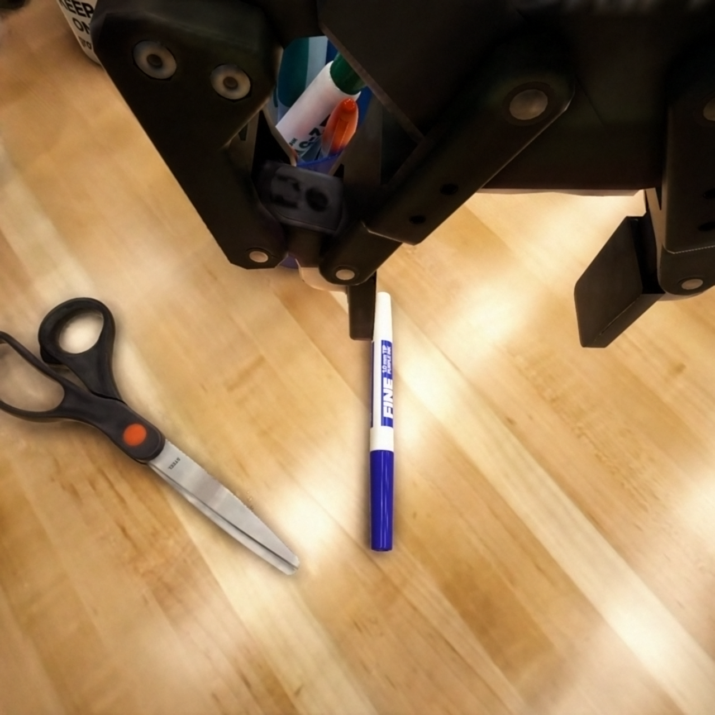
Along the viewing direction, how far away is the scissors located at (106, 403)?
approximately 26.4 cm

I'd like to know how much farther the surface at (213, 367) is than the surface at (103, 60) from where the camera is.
approximately 21.9 cm

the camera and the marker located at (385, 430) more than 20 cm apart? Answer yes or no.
yes

